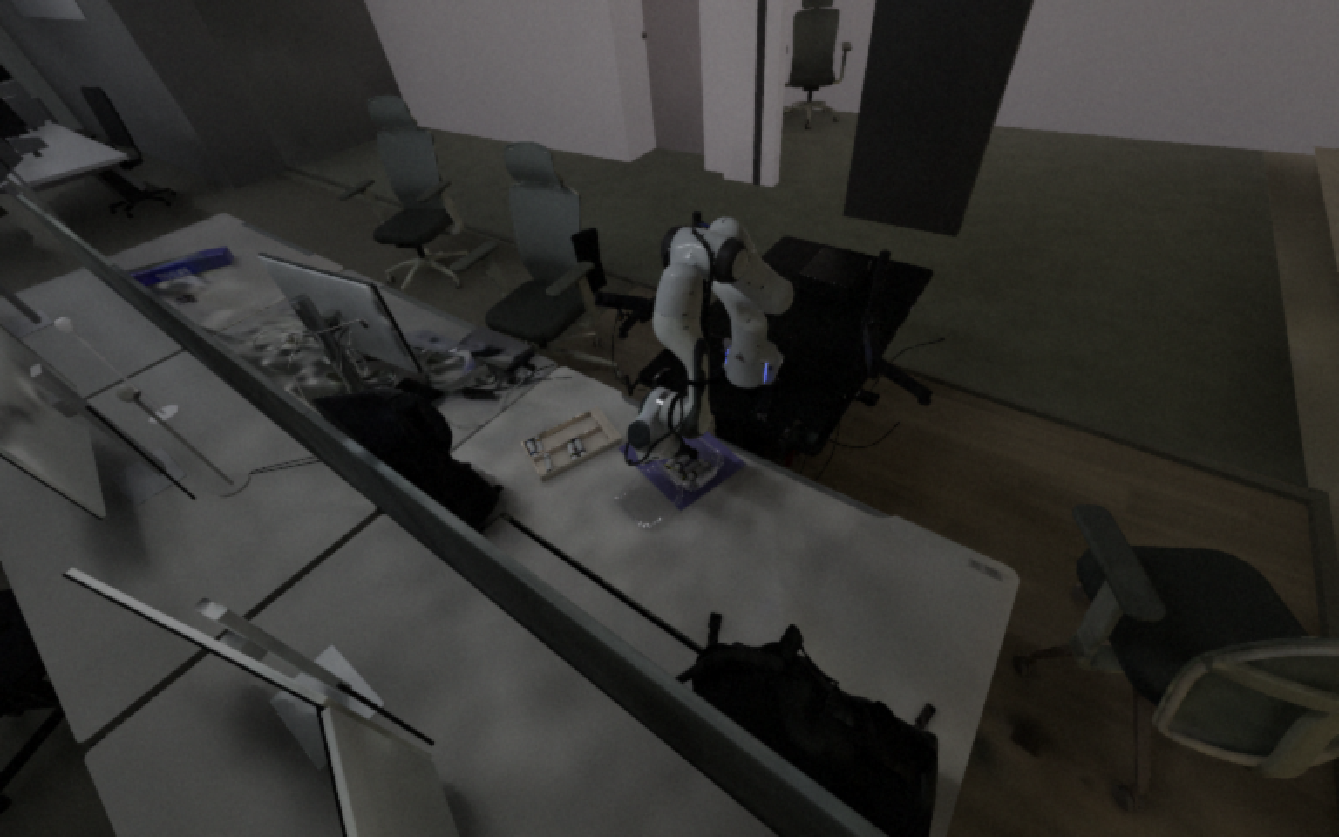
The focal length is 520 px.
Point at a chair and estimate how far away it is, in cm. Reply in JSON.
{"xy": [1245, 679], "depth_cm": 113.9}
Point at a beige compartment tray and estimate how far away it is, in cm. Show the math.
Position in the image: (604, 440)
Edge pixels: (532, 462), (610, 423)
Apparent size = √((610 - 532)² + (462 - 423)²) = 87 px
True size ≈ 28.0 cm
Distance from the camera = focal length · true size / apparent size = 520 · 28.0 / 87 = 167.4 cm
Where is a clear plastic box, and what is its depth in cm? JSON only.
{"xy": [640, 506], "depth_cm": 150.0}
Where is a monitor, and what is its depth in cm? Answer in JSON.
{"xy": [386, 342], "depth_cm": 186.0}
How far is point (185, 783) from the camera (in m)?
1.11
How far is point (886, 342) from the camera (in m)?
1.89
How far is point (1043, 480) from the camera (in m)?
2.30
